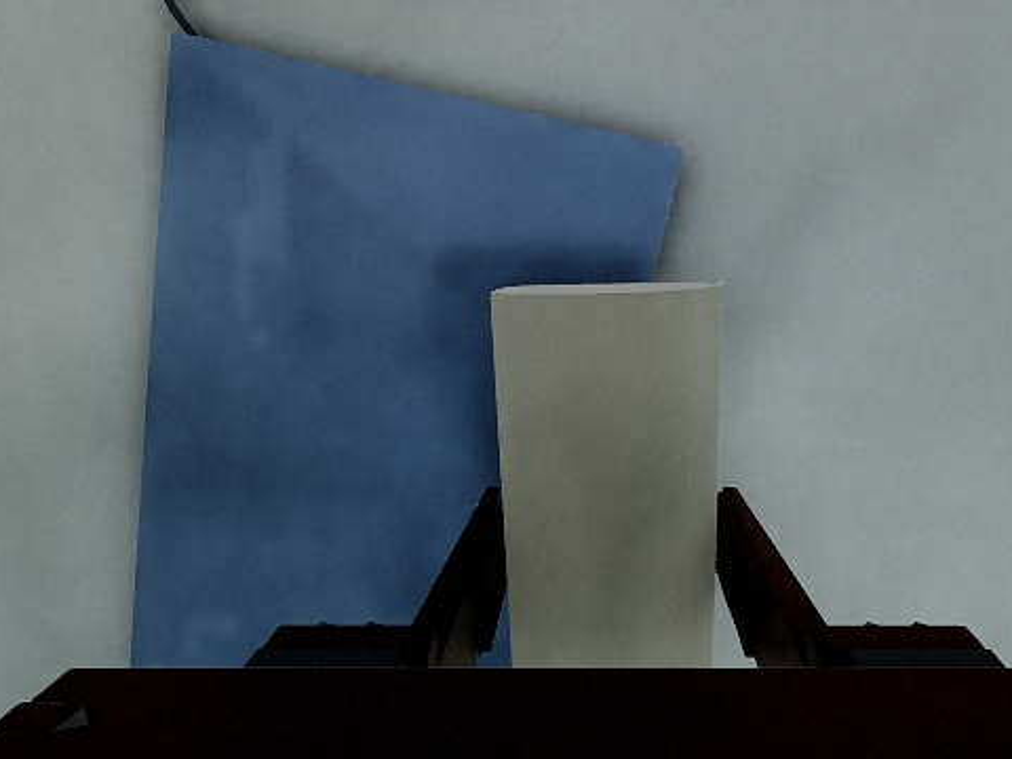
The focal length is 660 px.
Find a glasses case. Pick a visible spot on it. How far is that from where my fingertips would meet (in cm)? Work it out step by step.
Where the fingertips would meet: pixel (611, 525), depth ≈ 18.4 cm
Glasses case: pixel (585, 568), depth ≈ 15.5 cm
Ahead = object depth - fingertip depth = 15.5 - 18.4 = -2.9 cm
Right of the fingertips ≈ -0.7 cm
Down from the fingertips ≈ 0.4 cm
Distance = √(ahead² + right² + down²) = √((-2.9)² + (-0.7)² + 0.4²) = 3.0 cm
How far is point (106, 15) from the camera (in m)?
0.192
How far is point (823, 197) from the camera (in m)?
0.197
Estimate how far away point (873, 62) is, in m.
0.188
